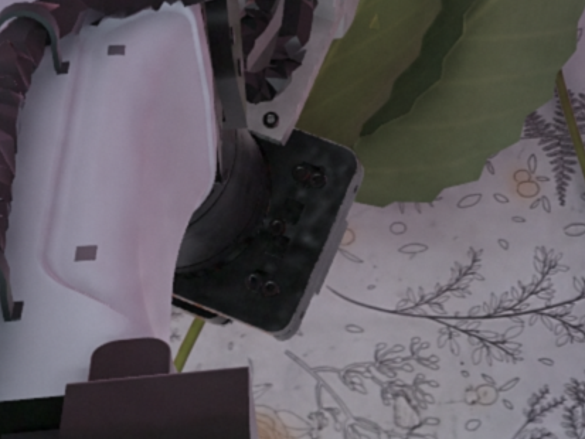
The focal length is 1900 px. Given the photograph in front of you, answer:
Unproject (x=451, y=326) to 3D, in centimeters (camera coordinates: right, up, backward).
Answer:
(6.3, -4.3, -76.0)

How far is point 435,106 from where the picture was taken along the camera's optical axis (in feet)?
2.377

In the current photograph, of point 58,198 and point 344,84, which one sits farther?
point 344,84

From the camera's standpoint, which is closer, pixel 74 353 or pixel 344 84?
pixel 74 353

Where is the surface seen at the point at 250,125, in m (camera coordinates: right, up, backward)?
(-0.014, 0.030, -0.612)

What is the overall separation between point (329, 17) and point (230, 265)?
93 millimetres

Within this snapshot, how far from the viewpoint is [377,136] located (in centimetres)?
72.5

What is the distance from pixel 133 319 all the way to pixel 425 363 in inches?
18.50

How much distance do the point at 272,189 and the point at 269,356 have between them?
0.161 m

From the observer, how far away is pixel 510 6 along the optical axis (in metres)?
0.727

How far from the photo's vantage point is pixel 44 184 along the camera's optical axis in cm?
32.8

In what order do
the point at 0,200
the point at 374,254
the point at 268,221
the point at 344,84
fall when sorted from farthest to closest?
the point at 374,254
the point at 344,84
the point at 268,221
the point at 0,200

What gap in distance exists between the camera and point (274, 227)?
0.608 meters

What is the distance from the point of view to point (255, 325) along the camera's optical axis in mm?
602

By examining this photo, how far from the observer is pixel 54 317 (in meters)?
0.287

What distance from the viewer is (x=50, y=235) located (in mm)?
314

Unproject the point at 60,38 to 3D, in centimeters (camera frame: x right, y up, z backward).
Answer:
(-4.6, 3.6, -37.5)

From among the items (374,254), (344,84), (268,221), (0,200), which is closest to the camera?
(0,200)

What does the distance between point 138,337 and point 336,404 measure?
47.0 cm

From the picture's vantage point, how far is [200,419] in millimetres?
253

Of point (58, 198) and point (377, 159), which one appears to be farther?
point (377, 159)

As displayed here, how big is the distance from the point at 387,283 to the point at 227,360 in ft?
0.237
